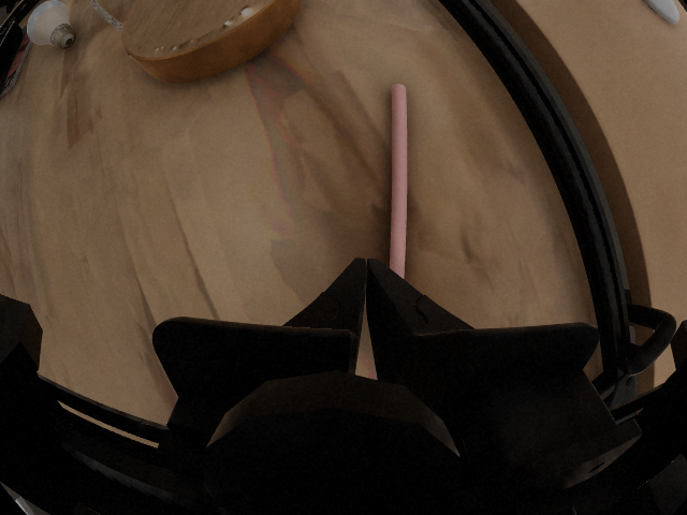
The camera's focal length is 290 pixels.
(1) From the camera's perspective on the wrist, up or down to point at the pink stick? Tell me briefly.
Solution: Up, in the camera frame.
(2) left or right to line up w/ the pink stick? Tell me briefly.
Solution: Right for the pink stick.
(3) How far vertically does the point at (510,98) sit from the gripper's forward line, in the gripper's own frame? A rough figure will do. Answer in a sentence.
Solution: Jog 8 centimetres up.
(4) What's the fingertip-to-target distance if the target is the point at (135,129)? A rough figure will do. Tell me briefly.
Solution: 20 centimetres from the fingertips.
(5) Distance the end effector must still advance to draw level with the point at (440,202)? A rough figure will do. Tell me briefly.
Solution: Estimated 6 centimetres.
(6) gripper pushed 20 centimetres where it points... still short of the pink stick? Write 1 for yes and 0 for no.
Solution: 0
(7) Tell me how to nudge the arm so it's aiming right at the point at (440,202). A rough figure will do. Answer in a sentence.
Solution: The offset is 5 centimetres to the right and 1 centimetre up.
